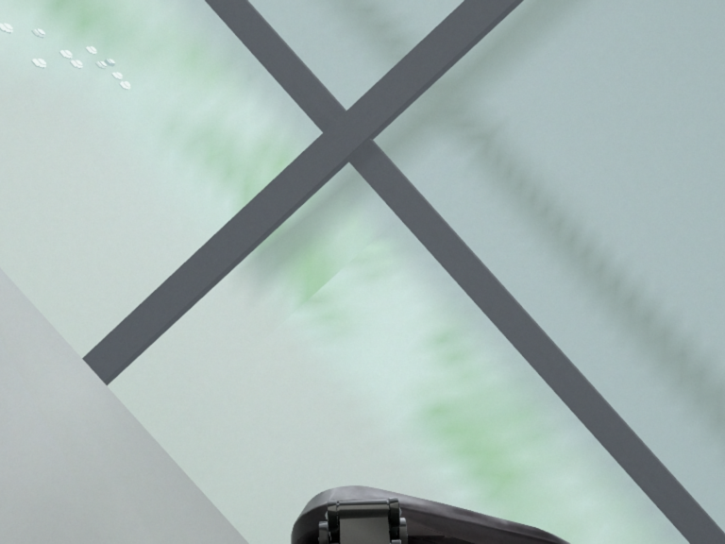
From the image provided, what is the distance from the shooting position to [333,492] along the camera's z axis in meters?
0.480

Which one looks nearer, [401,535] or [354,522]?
[354,522]

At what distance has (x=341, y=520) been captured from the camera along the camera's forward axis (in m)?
0.230

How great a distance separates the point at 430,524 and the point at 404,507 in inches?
0.61

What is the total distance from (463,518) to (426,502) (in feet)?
0.067

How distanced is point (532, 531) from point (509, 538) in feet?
0.066

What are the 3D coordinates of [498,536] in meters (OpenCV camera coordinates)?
(0.070, 0.136, 0.483)

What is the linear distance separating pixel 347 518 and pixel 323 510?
24.7cm

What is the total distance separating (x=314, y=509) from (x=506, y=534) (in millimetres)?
101

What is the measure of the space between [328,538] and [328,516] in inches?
1.67

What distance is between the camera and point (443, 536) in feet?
1.546

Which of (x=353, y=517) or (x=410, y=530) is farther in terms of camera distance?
(x=410, y=530)

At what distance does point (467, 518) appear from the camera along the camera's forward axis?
1.596ft

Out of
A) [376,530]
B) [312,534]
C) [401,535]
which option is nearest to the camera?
[376,530]

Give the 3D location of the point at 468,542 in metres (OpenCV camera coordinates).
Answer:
(0.053, 0.136, 0.473)

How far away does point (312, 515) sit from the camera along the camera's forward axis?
0.472 meters

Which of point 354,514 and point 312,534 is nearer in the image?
point 354,514

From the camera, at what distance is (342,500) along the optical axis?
18.55 inches

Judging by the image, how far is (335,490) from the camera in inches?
18.95

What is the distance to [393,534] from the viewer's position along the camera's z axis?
0.248 metres

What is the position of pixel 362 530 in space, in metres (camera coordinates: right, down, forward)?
(0.000, 0.063, 0.228)

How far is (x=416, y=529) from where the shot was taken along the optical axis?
469 millimetres

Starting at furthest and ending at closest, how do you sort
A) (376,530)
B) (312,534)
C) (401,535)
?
(312,534)
(401,535)
(376,530)
